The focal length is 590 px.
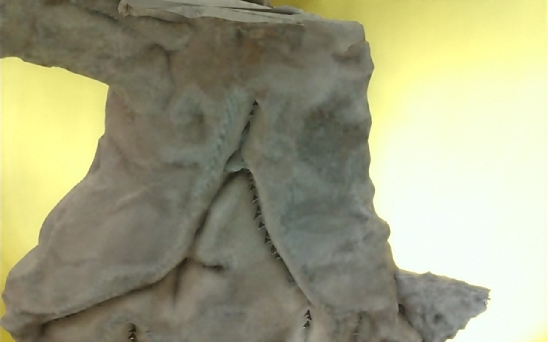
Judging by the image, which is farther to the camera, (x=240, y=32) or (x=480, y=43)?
(x=480, y=43)

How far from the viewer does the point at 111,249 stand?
0.214 ft

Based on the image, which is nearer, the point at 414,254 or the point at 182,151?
the point at 182,151

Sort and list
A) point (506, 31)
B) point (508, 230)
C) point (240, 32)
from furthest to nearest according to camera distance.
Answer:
point (508, 230) > point (506, 31) > point (240, 32)

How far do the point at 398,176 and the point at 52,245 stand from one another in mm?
98

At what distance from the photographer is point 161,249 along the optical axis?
64 mm

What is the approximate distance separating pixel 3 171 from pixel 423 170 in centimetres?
10.5

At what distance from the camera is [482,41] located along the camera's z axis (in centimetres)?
13.3

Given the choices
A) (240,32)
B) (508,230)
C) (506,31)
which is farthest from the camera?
(508,230)

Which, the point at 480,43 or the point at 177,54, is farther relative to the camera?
the point at 480,43

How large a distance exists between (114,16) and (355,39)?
0.025m

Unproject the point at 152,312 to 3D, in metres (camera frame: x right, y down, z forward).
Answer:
(-0.014, 0.016, 0.066)

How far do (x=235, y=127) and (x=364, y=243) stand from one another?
0.020 metres

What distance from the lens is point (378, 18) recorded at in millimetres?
131

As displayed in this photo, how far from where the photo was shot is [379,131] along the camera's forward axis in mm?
143

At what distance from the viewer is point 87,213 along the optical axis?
2.68 inches

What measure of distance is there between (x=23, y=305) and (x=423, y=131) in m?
0.102

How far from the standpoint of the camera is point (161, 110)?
64 mm

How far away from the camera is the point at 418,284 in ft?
0.242

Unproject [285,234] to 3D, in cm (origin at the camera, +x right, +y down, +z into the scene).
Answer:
(0.1, 0.7, 6.3)

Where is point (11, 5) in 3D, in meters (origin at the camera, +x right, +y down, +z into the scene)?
(-0.024, -0.015, 0.055)

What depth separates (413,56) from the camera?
0.443 feet
